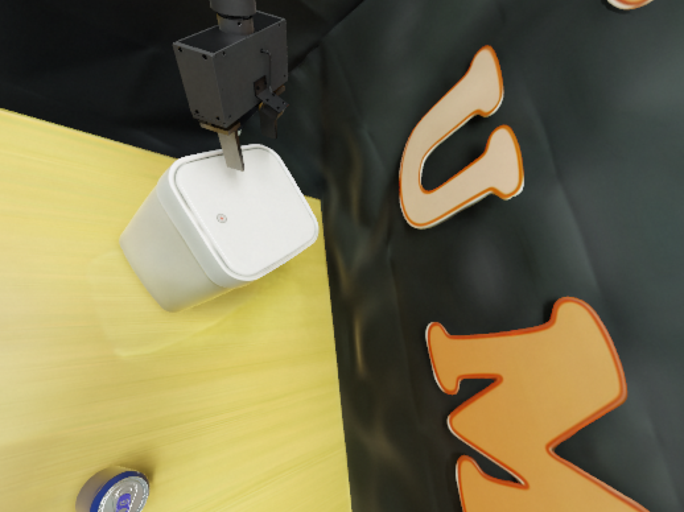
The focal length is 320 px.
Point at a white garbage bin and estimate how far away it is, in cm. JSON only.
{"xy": [173, 243], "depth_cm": 52.1}
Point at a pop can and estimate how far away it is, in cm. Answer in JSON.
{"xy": [120, 502], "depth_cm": 44.2}
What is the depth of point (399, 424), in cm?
66.2
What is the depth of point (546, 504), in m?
0.43
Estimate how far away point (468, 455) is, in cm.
52.9
